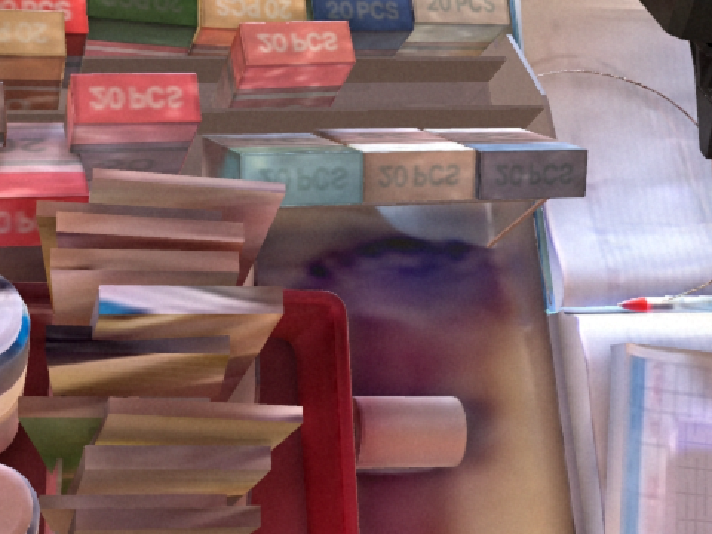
### The spot at (490, 6) farther than the spot at (281, 152) by? Round it. Reply in plain English.
The spot at (490, 6) sits 14 cm further back.

### Tell me how far into the scene the spot at (700, 328) sits, measured from the camera. Round it. Reply in plain English.
It's about 76 cm away.

### the depth at the spot at (334, 144)? Round it. Reply in plain English.
61 cm, roughly.

### Guess how far the spot at (49, 522) is from the lens. Round it. Reply in plain English.
54 cm.

### I'm checking: the spot at (680, 423) further than 100 cm from the camera? Reply YES or NO.
NO

### how far apart the spot at (490, 6) and the spot at (700, 328)
Round it. Reply in plain English.
It's about 22 cm.

